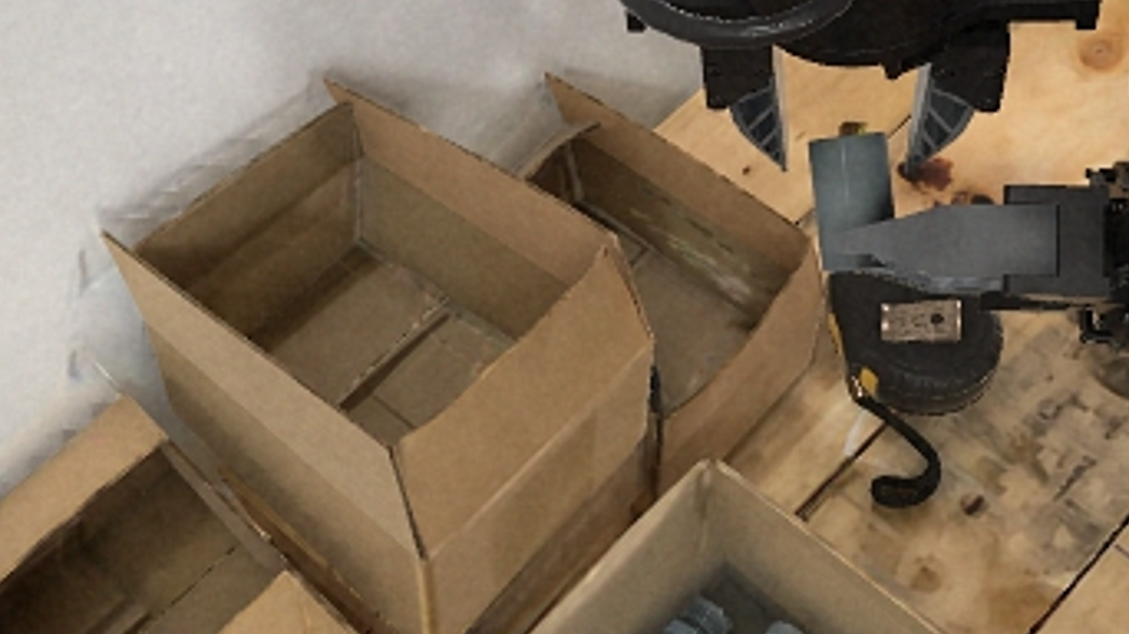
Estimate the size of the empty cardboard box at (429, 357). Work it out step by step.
Physical size: about 19.4 cm
Endpoints: (234, 168), (580, 504)
Apparent size = sqrt((580 - 234)^2 + (504 - 168)^2) = 482 px
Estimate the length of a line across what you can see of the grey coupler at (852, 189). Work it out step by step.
Physical size: about 4.8 cm
Endpoints: (846, 135), (861, 270)
Apparent size = sqrt((861 - 846)^2 + (270 - 135)^2) = 136 px
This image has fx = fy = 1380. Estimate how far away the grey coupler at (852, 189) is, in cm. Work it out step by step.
Depth = focal length * physical size / apparent size = 1380 * 4.8 / 136 = 48.7 cm
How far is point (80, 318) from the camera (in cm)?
58.3
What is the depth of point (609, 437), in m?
0.545
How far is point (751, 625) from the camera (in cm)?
63.9
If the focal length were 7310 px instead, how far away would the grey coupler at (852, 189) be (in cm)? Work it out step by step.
Depth = focal length * physical size / apparent size = 7310 * 4.8 / 136 = 258.0 cm
